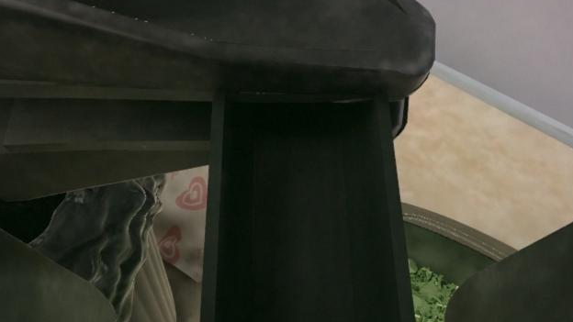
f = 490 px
Q1. How far is the spot at pixel (20, 172) from where the picture was taken (m)?
A1. 0.088

Q2. What depth does the camera see the spot at pixel (379, 99) at (m)?
A2. 0.064

Q3. Tell me how far it is between the spot at pixel (362, 271) and the spot at pixel (188, 228). Use m.
A3. 0.393

Q4. Tell me the distance between the camera and the spot at pixel (199, 182). Use m.
A4. 0.447

Q5. Can you measure the spot at pixel (379, 99) to the spot at pixel (20, 172) (m)?
A5. 0.065

Q6. How far away does the spot at pixel (362, 271) sit from the point where this was shot (m)?
A6. 0.064

Q7. Work out how far the spot at pixel (129, 271) is from the camera's viewpoint. Use m.
A7. 0.206

